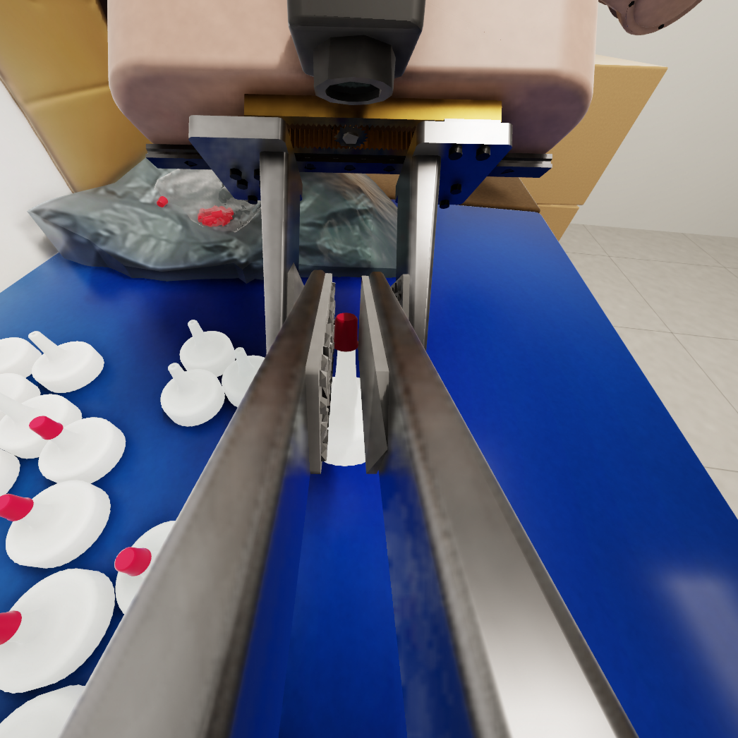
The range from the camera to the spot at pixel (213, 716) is 1.7 centimetres.
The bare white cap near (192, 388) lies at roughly 16.3 centimetres from the camera.
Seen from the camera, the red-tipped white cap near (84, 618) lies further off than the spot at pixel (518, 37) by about 4.0 centimetres.
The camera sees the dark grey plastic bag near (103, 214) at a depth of 23.5 centimetres.
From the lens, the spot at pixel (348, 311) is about 24.0 centimetres away.
